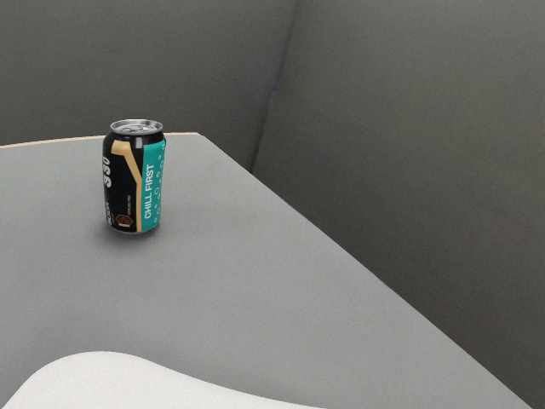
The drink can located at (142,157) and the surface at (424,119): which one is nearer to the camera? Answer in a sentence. The drink can located at (142,157) is the nearer one.
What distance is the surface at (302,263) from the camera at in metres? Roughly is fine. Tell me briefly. Looks like 0.32 m.
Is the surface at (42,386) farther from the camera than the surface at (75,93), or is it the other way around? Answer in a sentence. The farther one is the surface at (75,93).
